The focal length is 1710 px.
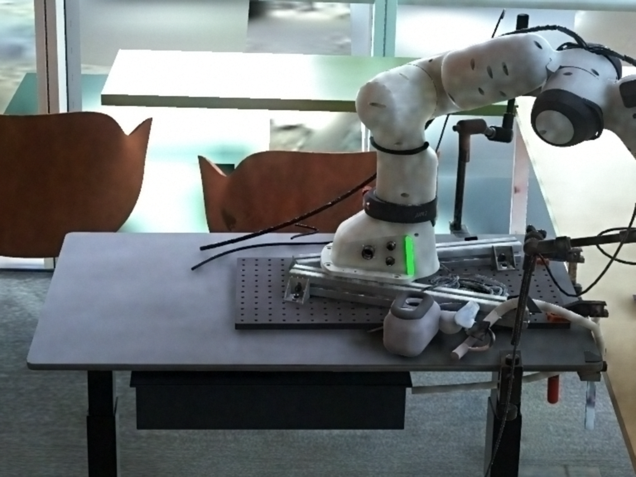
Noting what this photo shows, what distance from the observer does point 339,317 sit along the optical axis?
3108mm

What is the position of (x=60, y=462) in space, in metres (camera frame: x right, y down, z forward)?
(-0.645, 0.560, 4.274)

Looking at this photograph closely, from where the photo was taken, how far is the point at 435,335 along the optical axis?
10.080 feet

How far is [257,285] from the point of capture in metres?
3.237

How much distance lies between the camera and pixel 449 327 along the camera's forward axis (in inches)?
118.80

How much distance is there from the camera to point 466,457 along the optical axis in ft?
14.281

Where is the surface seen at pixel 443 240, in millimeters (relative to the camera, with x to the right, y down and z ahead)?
(256, 4, 3494)

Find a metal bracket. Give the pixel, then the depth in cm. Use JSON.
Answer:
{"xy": [508, 265], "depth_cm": 332.4}

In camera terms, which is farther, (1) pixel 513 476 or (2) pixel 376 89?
(1) pixel 513 476

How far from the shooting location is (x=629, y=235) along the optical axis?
2805 millimetres

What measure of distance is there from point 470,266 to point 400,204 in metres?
0.286

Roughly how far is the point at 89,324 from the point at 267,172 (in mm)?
1174

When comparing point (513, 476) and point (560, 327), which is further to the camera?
point (513, 476)

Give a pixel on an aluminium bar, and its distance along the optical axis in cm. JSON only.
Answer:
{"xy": [445, 250], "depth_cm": 329.5}

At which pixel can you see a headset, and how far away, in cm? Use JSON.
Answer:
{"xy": [420, 315], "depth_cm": 295.6}

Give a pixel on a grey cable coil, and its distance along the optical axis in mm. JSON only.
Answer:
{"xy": [461, 285], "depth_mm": 3226}

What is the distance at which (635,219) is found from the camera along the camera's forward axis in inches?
153.65

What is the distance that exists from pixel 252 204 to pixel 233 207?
6.8cm

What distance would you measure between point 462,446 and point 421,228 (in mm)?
1402

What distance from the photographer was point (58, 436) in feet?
14.422

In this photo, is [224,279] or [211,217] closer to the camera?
[224,279]
